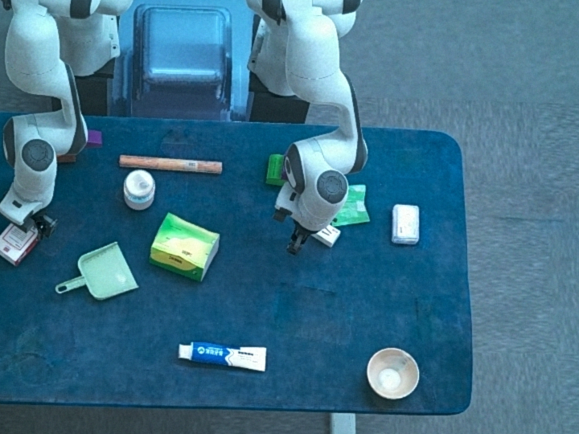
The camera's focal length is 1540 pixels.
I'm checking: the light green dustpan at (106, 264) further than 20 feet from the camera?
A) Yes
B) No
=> B
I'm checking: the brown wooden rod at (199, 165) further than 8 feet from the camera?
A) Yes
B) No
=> A
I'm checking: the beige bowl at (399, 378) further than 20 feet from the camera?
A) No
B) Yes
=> A
